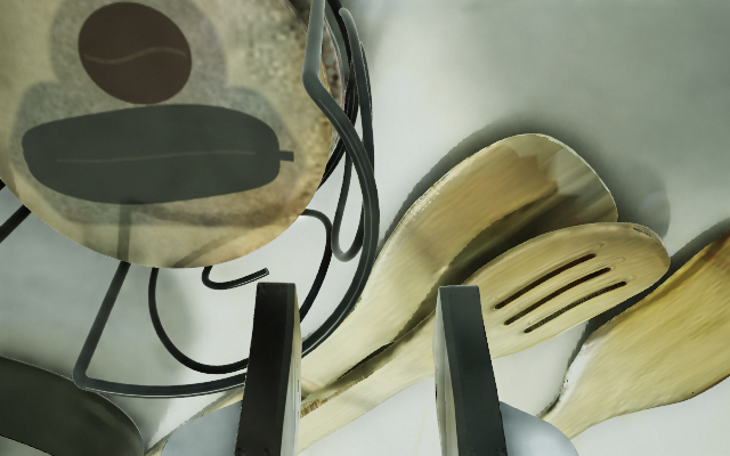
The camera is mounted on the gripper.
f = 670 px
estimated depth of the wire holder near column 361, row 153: 0.138 m
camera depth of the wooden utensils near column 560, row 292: 0.249 m
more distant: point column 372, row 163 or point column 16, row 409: point column 16, row 409
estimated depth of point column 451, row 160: 0.233 m
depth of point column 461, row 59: 0.214 m
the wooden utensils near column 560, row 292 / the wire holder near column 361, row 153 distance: 0.140 m
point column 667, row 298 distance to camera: 0.256 m
